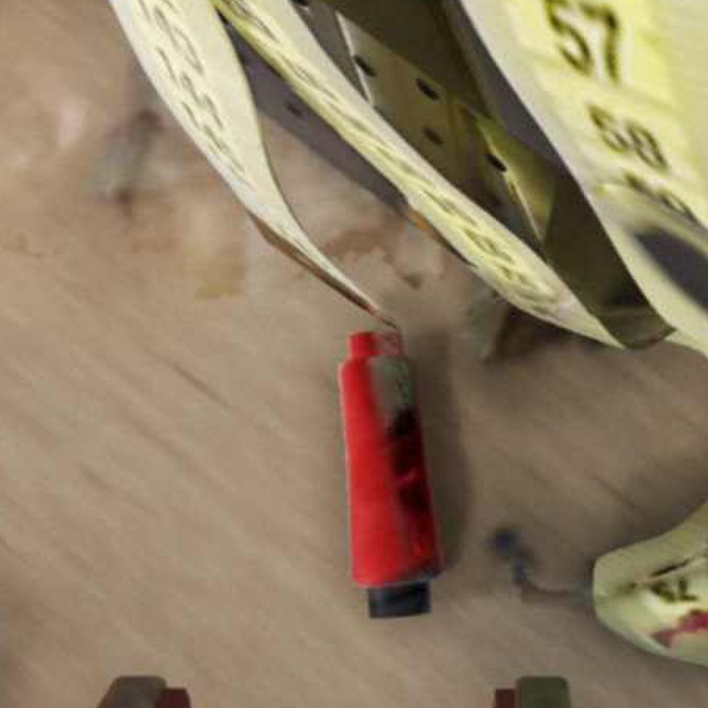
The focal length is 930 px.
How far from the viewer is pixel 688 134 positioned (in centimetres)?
5.2

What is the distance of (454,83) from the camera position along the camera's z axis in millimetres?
83

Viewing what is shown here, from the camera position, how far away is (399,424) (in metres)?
0.166

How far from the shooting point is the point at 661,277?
8.3 cm

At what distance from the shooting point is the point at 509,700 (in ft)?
0.291

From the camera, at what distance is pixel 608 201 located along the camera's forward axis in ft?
0.244

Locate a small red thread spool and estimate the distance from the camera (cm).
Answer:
[382,448], 16.4 cm

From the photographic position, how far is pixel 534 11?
0.053m
